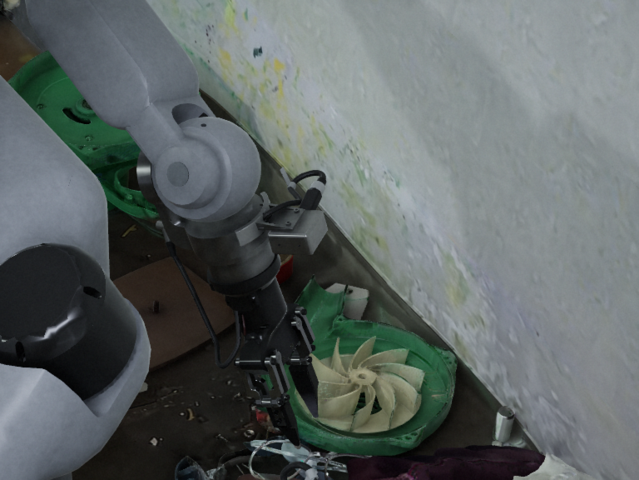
How far away from the viewer does the cream fan impeller near 333,378 sit? Answer: Roughly 2.55 m.
Which is at a greater distance from the camera, point 636,167 or point 254,76? Answer: Point 254,76.
How far from the camera would you say the small metal tube near 507,420 is? Answer: Roughly 2.54 m.
please estimate depth for point 609,413 Answer: Roughly 2.40 m.
How far back from the lens is point 140,139? Answer: Roughly 2.26 m.
Of the two, point 64,212 and point 256,281, which one is farther back? Answer: Point 256,281.
Estimate the camera's range to point 215,92. Answer: Roughly 2.90 m.
